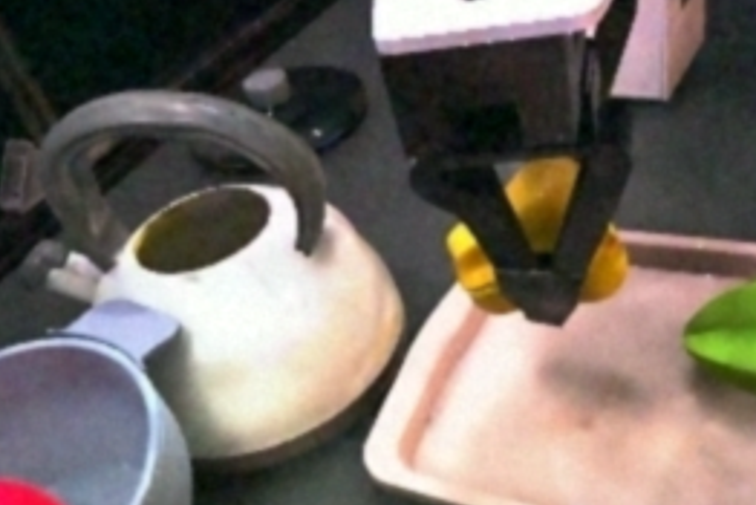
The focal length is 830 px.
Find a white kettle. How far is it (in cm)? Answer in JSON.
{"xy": [264, 370], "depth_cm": 29.1}
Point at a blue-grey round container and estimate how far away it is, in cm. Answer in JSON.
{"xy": [53, 431], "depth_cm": 30.9}
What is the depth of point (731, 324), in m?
0.279
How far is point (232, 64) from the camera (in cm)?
56.8
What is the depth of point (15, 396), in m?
0.299
